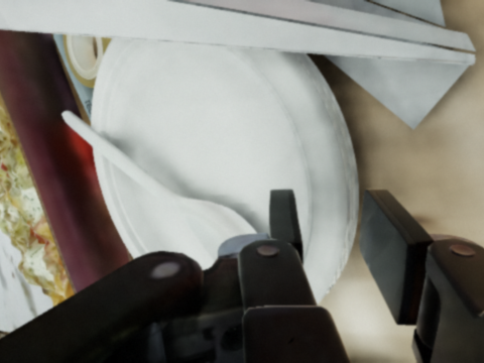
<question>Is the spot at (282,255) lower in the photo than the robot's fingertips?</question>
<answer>yes</answer>
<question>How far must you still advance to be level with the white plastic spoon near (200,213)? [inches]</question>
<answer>approx. 2.1 in</answer>
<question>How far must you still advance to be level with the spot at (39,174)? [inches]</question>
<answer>approx. 3.8 in</answer>
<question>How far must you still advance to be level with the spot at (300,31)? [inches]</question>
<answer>approx. 0.3 in</answer>
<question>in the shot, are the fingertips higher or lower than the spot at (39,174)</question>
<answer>lower</answer>
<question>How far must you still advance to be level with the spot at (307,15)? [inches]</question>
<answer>approx. 0.3 in</answer>
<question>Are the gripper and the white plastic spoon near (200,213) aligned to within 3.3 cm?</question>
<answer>no</answer>
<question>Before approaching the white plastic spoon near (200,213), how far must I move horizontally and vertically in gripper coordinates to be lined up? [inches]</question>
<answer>left: 2.0 in, down: 0.9 in</answer>
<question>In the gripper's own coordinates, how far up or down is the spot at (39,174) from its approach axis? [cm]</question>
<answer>down: 1.6 cm</answer>
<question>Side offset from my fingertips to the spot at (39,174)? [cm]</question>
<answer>left: 15.3 cm</answer>
